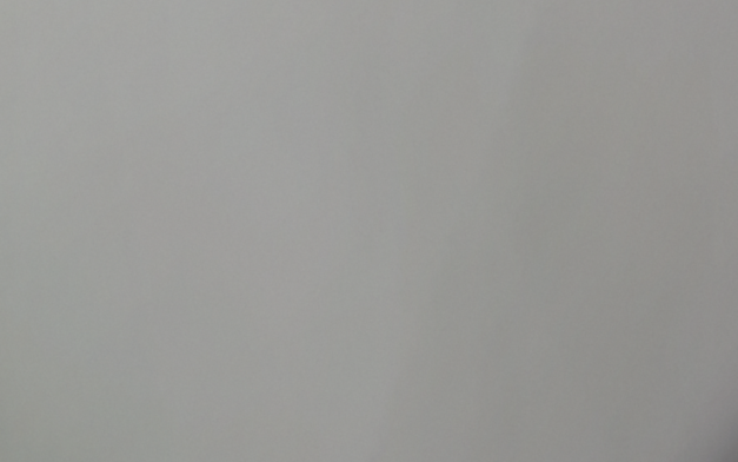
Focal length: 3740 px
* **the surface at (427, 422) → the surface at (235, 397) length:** 6.0 cm
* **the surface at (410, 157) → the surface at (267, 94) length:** 4.5 cm
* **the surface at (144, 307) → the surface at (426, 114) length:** 7.9 cm
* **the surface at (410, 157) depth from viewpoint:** 56.8 cm
